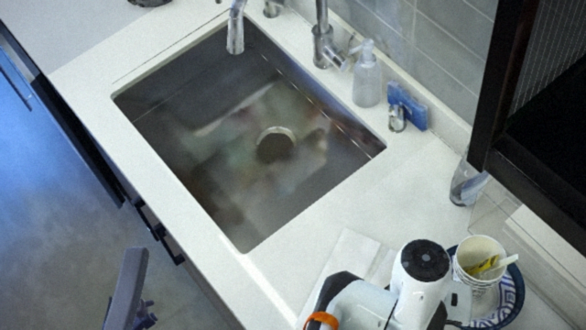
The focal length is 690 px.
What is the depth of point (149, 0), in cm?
179.4
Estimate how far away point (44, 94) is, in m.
1.84
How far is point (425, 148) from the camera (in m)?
1.51
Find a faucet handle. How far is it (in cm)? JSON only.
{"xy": [340, 61], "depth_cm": 155.6}
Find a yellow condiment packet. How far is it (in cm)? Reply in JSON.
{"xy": [473, 271], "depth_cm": 123.5}
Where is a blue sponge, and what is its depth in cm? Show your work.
Location: (420, 115)
Edges: (387, 87), (427, 122)
Size in pixels = √((427 - 387)² + (122 - 87)²) = 53 px
Real size ≈ 12.0 cm
Depth = focal length × real size / size in pixels = 690 × 12.0 / 53 = 156.2 cm
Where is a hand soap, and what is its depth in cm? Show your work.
Location: (361, 88)
Edges: (353, 74), (380, 72)
Size in pixels = √((380 - 353)² + (74 - 72)²) = 27 px
Real size ≈ 5.9 cm
Depth = focal length × real size / size in pixels = 690 × 5.9 / 27 = 150.8 cm
